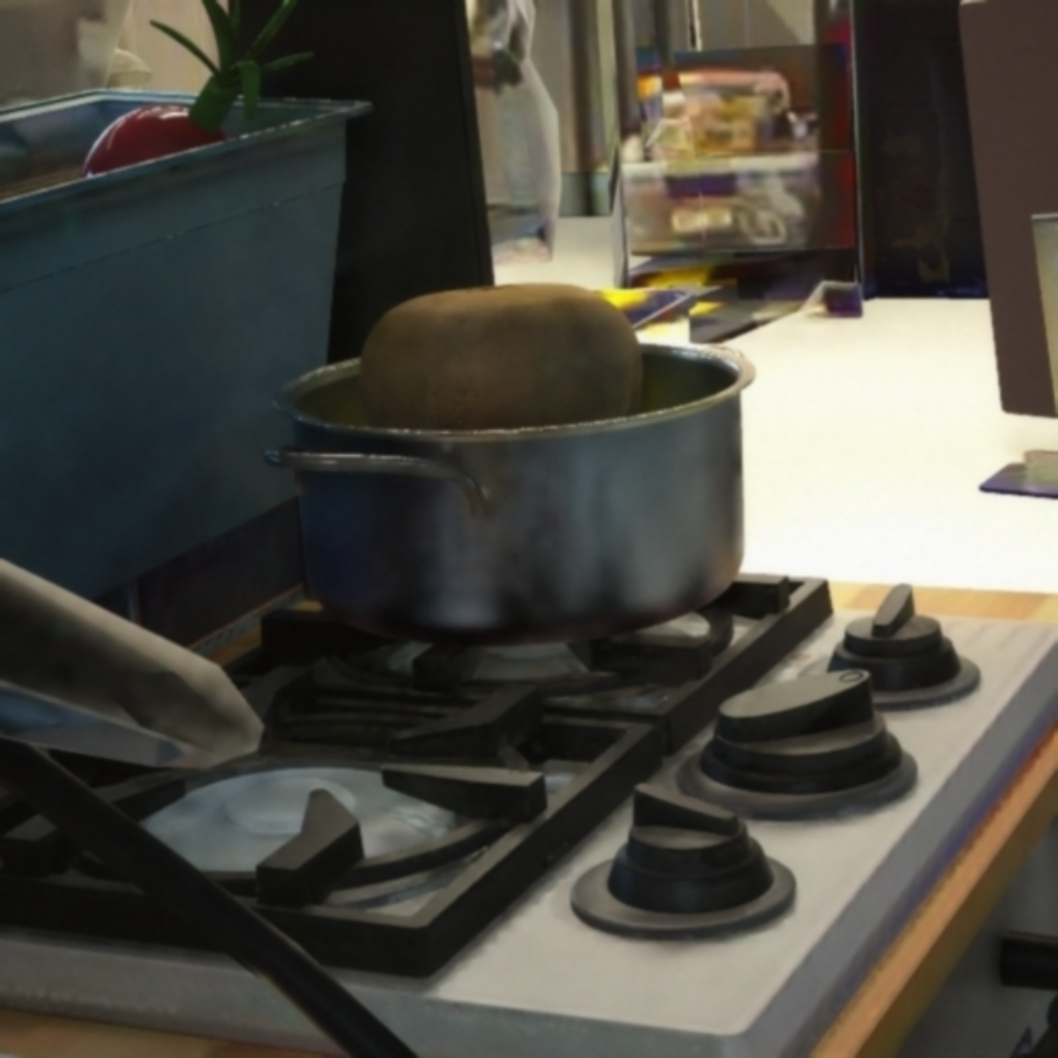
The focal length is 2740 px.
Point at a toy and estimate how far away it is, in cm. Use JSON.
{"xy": [161, 133], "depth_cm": 80.1}
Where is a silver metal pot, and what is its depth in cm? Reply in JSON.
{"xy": [612, 511], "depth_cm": 71.3}
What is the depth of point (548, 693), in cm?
72.7
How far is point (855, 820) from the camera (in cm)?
65.1
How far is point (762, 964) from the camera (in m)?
0.573
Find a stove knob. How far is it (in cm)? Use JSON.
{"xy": [835, 751], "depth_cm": 65.8}
